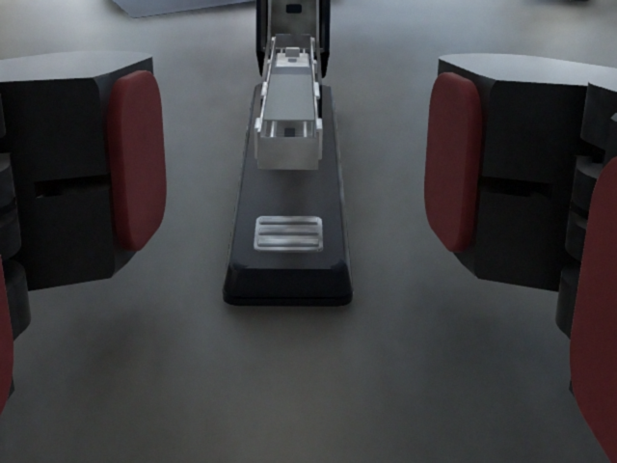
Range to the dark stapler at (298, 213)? 186 mm.
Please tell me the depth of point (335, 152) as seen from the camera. 216 mm.
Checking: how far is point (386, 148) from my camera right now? 241 mm.
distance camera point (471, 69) 136 mm.
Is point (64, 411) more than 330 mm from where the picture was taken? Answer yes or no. No.
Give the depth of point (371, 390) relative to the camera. 147 mm.
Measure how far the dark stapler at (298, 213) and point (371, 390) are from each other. 57 mm.
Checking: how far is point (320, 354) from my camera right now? 155 mm.
